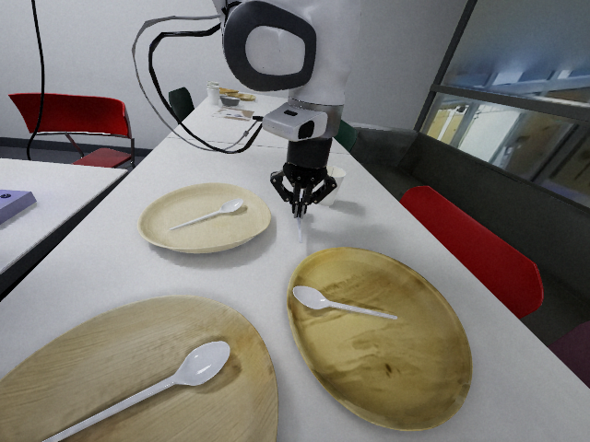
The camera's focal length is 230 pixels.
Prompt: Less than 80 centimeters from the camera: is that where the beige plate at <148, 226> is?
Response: yep

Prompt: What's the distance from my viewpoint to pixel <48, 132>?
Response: 116.8 centimeters

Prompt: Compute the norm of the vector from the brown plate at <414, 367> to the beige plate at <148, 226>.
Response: 48.0 centimeters

